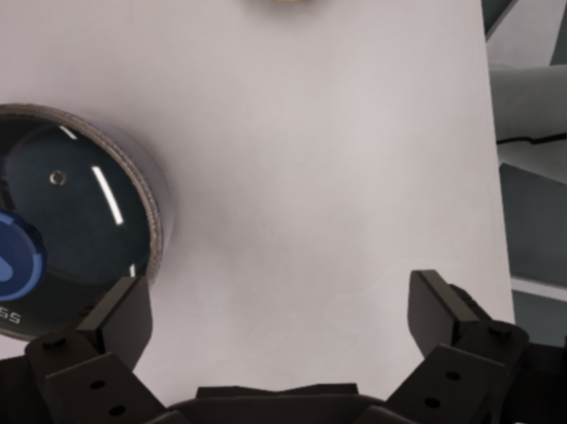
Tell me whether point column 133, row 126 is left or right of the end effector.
left
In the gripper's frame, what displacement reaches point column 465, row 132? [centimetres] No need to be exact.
16 cm right, 4 cm up, 25 cm forward
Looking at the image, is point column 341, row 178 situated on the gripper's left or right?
right
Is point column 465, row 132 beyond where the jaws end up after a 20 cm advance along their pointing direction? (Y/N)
Y
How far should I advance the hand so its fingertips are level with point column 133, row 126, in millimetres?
247 mm
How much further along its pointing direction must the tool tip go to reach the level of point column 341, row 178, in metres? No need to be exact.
0.25 m
